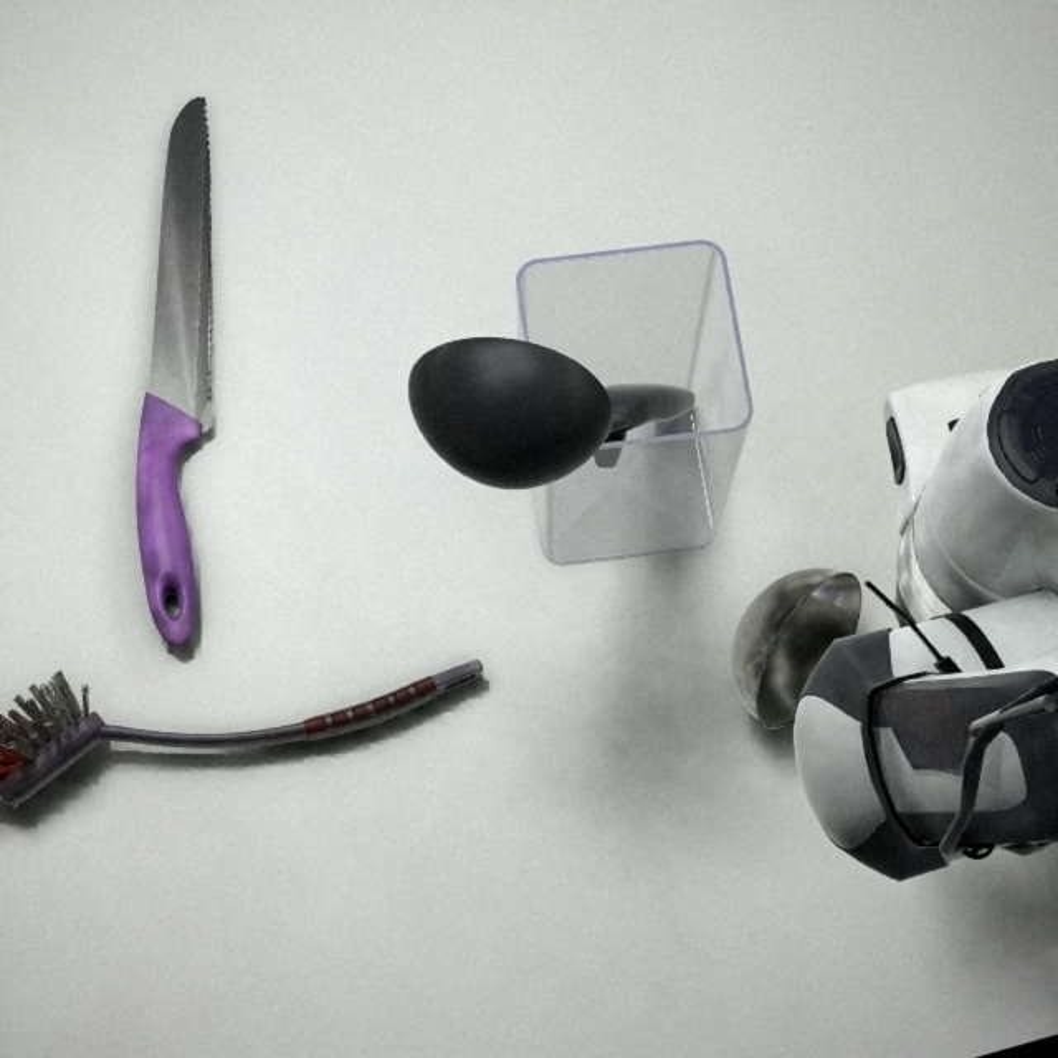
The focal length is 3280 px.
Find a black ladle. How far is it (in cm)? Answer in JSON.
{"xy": [505, 435], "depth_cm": 146.1}
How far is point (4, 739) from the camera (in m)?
1.671
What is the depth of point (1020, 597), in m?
1.321
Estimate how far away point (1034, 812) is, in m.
1.140
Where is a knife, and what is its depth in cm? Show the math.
Location: (182, 220)
Edges: (150, 369), (208, 374)
Span in the image = √((208 - 150)² + (374 - 369)²) = 58 px
True span ≈ 3.1 cm
Distance = focal length · true span / span in the image = 3280 · 3.1 / 58 = 175.3 cm
